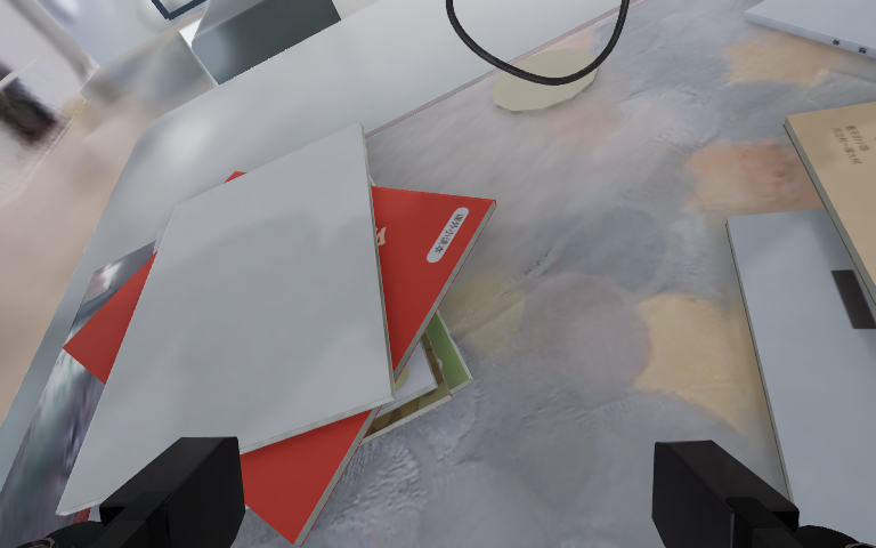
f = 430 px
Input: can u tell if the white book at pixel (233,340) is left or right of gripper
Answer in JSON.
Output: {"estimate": "left"}
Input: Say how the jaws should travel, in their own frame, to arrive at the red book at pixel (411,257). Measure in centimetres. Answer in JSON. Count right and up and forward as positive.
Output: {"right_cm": -1.5, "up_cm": 2.4, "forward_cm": 14.6}
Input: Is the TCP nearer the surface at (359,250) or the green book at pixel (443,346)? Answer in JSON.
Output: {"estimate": "green book at pixel (443,346)"}
